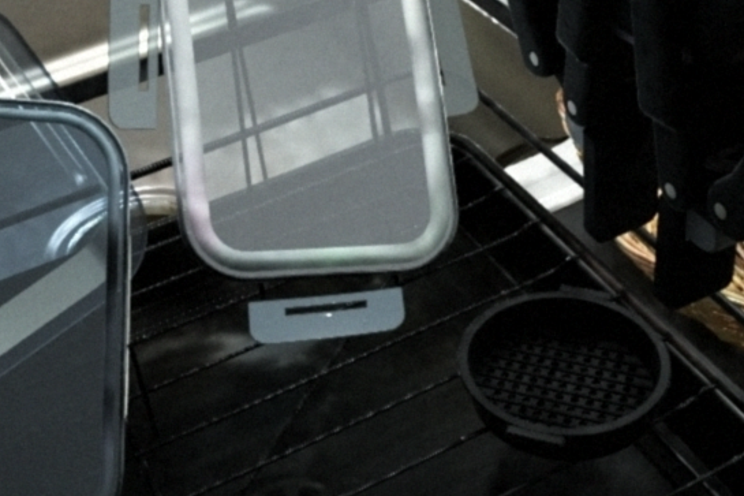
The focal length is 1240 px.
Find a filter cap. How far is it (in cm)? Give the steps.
Location: (642, 358)
Endpoints: (472, 400), (667, 348)
Span in pixels = √((667 - 472)² + (400 - 348)²) = 202 px
Real span ≈ 6.9 cm
Distance = focal length · real span / span in pixels = 1240 · 6.9 / 202 = 42.4 cm
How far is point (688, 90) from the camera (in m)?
0.29
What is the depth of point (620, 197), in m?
0.35
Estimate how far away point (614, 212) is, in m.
0.35
